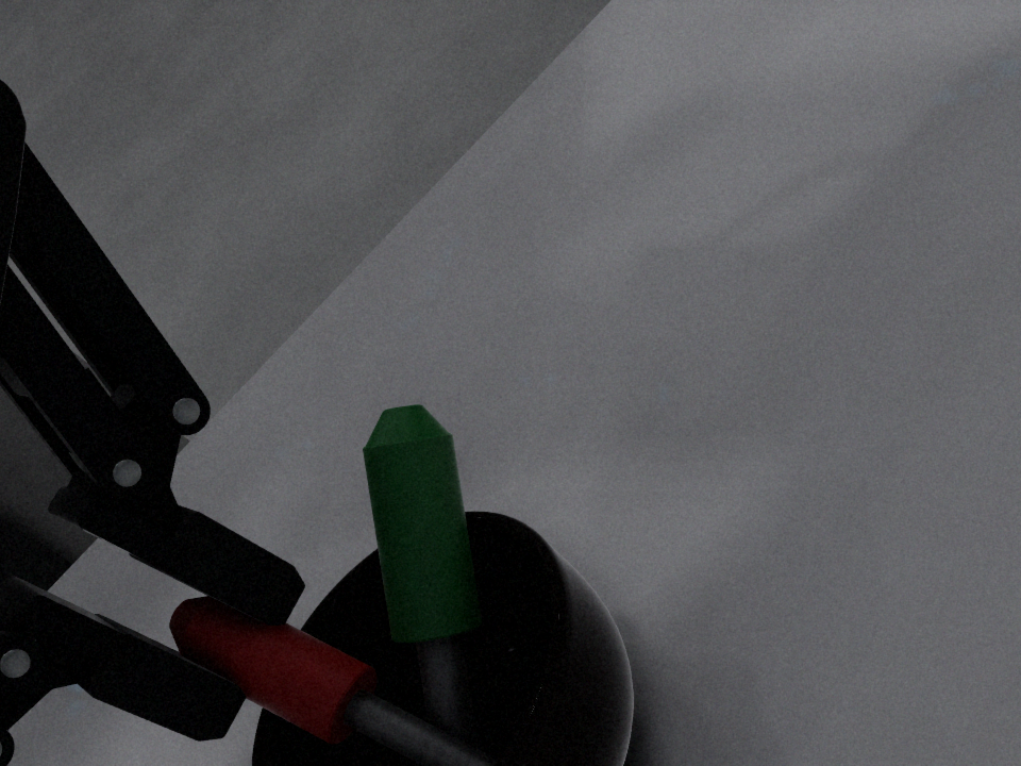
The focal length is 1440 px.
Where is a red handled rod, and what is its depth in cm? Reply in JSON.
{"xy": [287, 665], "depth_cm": 18.6}
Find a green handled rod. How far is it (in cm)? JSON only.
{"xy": [411, 531], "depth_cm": 18.6}
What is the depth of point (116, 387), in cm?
19.2
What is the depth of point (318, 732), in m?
0.186
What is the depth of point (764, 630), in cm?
19.4
